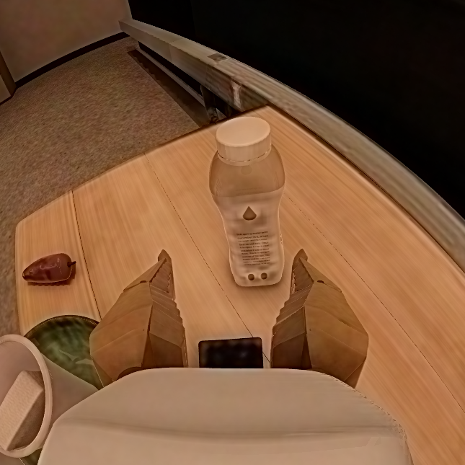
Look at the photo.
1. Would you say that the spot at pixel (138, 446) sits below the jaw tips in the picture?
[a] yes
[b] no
a
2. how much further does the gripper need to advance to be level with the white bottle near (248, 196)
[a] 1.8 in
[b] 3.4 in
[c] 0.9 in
a
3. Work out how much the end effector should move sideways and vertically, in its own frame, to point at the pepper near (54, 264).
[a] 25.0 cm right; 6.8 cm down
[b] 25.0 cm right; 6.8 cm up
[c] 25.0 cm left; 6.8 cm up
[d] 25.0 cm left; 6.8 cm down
d
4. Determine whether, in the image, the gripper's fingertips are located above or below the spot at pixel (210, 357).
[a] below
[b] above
b
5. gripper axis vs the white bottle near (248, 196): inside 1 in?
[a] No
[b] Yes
a
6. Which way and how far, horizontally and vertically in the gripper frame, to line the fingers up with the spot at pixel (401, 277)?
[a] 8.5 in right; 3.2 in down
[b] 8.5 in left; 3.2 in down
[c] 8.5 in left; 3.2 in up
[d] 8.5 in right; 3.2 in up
a
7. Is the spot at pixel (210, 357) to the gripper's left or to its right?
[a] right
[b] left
b
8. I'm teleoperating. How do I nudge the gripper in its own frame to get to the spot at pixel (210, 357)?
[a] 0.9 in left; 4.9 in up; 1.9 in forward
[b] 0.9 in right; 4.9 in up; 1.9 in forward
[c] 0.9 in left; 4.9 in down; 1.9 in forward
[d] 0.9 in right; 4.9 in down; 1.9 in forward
c
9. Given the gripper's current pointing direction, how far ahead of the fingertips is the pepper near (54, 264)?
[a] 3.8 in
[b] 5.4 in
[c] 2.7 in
b
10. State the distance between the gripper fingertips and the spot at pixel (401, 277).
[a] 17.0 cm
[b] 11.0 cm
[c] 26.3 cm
c
